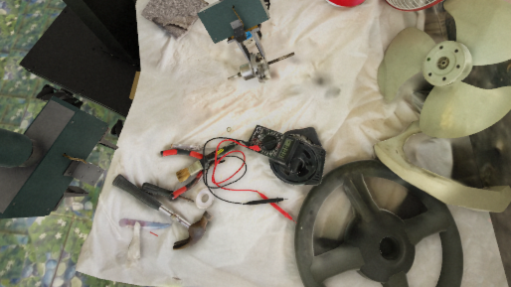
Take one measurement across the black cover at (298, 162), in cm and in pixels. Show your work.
True span ≈ 11.2 cm
Opposite edges: (288, 183), (308, 143)
Apparent span = √((308 − 288)² + (183 − 143)²) = 45 px
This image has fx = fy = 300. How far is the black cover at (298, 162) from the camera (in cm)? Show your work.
Depth = focal length × true span / apparent span = 300 × 11.2 / 45 = 74.7 cm
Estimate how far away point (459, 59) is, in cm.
70.3
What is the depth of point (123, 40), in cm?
105.2
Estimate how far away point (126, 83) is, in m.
1.158
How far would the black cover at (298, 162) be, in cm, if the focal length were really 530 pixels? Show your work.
Depth = focal length × true span / apparent span = 530 × 11.2 / 45 = 131.9 cm
